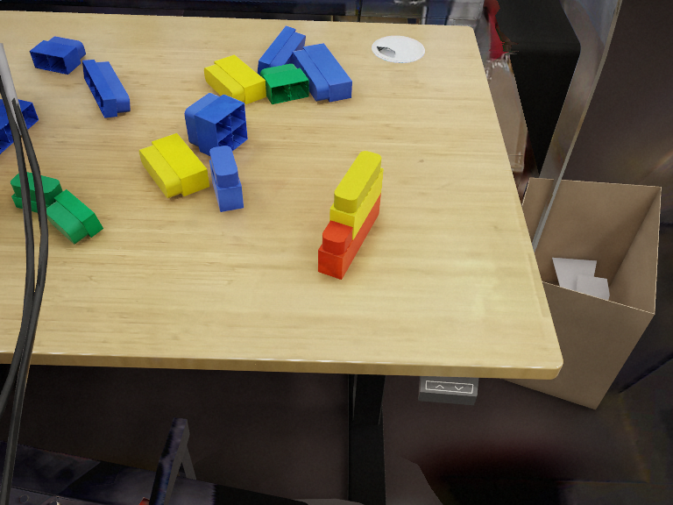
- Figure out whether the red block at pixel 329,252 or the yellow block at pixel 237,82 is nearer the camera.
- the red block
- Measure the straight-line distance from the large blue block at pixel 220,112 to the spot at pixel 259,146.
- about 8.1 cm
- Could you work out the distance between the red block at pixel 329,252 and the yellow block at pixel 237,82?
- about 39.5 cm
- Find the real distance, not the image one, between the spot at pixel 106,65 and the spot at pixel 329,191.
- about 44.4 cm
- Determine whether the large blue block at pixel 220,112 or the spot at pixel 376,172 is closer to the camera.
- the spot at pixel 376,172
- Looking at this photo, is the spot at pixel 305,32 or the spot at pixel 259,146 farther from where the picture was taken?
- the spot at pixel 305,32
